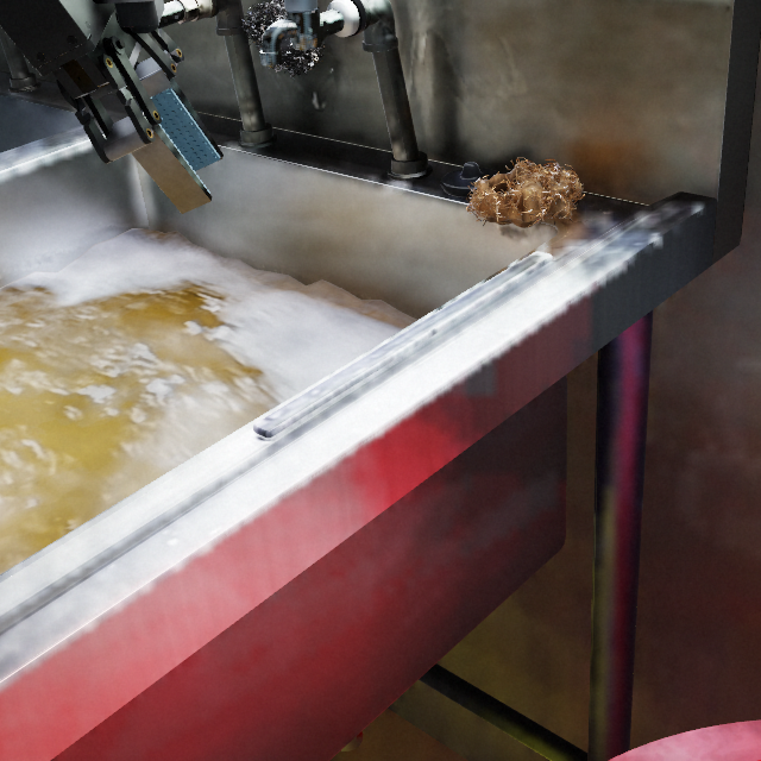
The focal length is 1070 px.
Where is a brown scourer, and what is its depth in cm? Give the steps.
Pixel: (510, 201)
Opposite edges: (469, 189), (582, 196)
Apparent span = √((582 − 469)² + (196 − 189)²) = 113 px
Physical span ≈ 8.0 cm
Distance from the camera = focal length × physical span / apparent span = 1070 × 8.0 / 113 = 75.8 cm
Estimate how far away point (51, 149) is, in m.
1.02
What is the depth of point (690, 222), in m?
0.70
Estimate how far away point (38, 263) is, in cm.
103.5
